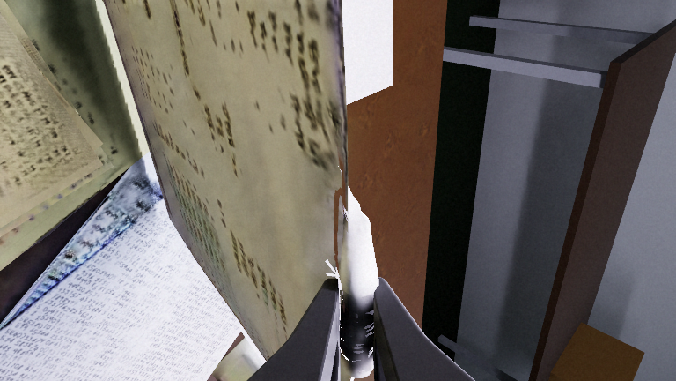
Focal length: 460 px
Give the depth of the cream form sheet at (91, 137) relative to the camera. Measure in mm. 300
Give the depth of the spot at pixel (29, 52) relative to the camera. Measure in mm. 262
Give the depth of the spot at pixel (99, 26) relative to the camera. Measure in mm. 285
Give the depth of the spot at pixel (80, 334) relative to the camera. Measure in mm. 343
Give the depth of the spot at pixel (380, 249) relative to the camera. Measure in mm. 627
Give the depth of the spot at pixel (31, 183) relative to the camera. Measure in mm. 282
